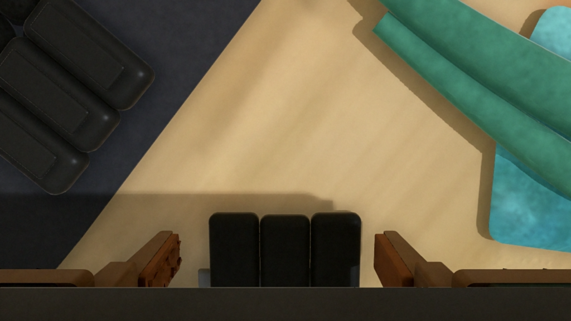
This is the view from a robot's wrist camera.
- Depth of the black rounded block near <74, 51> from the viewer?
- Approximately 0.133 meters.
- Depth of the surface at <182, 299> from the viewer?
- Approximately 0.065 meters.
- Depth of the surface at <36, 77> from the viewer?
- Approximately 0.134 meters.
